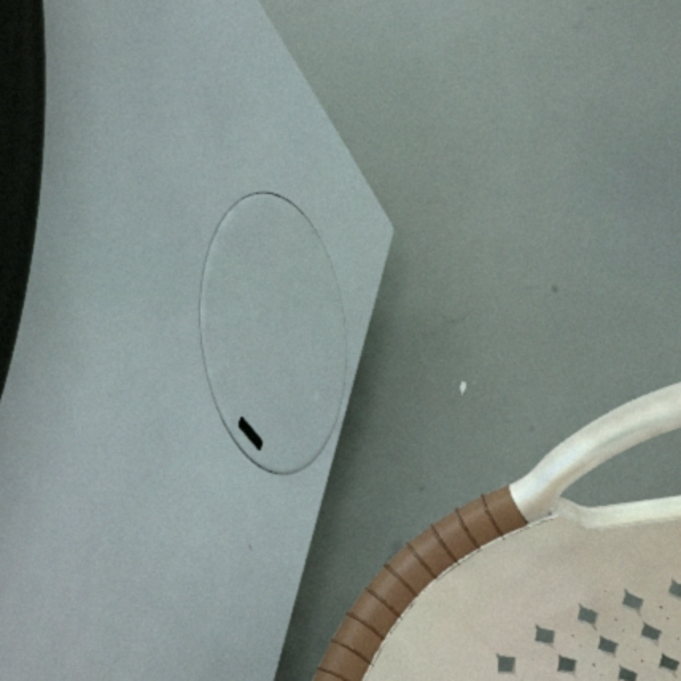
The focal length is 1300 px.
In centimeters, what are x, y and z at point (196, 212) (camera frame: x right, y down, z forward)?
(-5.1, -4.6, 46.5)

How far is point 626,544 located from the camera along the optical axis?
13.25 inches

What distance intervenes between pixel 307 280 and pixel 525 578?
0.215 m

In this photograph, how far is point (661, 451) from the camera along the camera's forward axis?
50.1cm

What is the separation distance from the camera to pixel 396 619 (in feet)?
1.079

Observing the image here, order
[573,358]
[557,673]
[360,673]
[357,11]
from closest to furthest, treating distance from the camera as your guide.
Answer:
[360,673] → [557,673] → [573,358] → [357,11]

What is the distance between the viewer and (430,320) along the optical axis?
0.606 m

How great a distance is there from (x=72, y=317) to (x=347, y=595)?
0.628ft

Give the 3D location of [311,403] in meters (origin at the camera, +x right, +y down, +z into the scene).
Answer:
(-0.012, 0.025, 0.524)

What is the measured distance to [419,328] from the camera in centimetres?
60.6

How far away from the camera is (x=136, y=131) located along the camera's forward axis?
43.7cm

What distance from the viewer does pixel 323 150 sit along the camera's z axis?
1.816 feet

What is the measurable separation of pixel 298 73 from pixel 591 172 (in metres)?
0.159

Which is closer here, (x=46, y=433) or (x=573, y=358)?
(x=46, y=433)

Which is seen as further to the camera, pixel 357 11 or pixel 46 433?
pixel 357 11

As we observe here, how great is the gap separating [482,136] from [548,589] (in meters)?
0.366

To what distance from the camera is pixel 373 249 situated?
588 mm
